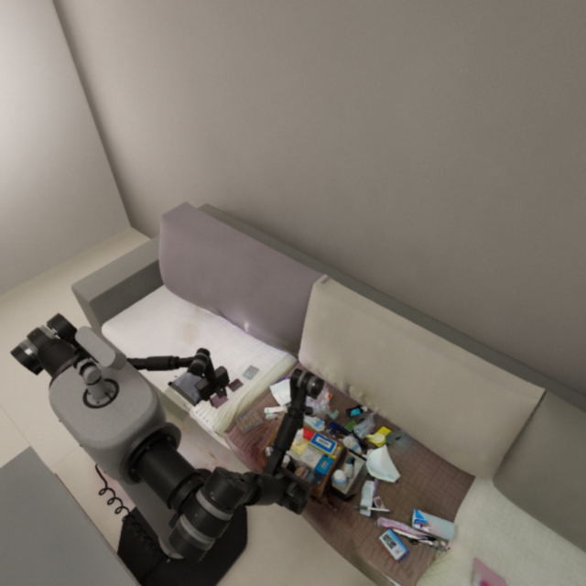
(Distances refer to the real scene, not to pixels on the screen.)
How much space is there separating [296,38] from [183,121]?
3.140ft

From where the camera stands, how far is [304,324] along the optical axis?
1922mm

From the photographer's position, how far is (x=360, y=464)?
172.2 centimetres

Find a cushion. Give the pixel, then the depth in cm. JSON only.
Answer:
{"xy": [462, 413], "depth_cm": 152.6}

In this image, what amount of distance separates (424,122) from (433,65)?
6.85 inches

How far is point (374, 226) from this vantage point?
71.92 inches

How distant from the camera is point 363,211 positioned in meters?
1.82

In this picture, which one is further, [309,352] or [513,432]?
[309,352]

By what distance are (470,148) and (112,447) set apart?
1.36m

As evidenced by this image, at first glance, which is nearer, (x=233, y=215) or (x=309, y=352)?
(x=309, y=352)

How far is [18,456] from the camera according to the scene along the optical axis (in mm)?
1689

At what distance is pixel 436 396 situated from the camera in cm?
157.3

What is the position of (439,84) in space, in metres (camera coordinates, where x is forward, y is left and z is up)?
(1.327, -0.460, 0.651)

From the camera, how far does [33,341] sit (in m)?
1.32

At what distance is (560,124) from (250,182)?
1.43 meters

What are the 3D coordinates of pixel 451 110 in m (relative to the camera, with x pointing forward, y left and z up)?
(1.346, -0.504, 0.579)

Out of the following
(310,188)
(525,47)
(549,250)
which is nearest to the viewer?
(525,47)

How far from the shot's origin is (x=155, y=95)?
235.7cm
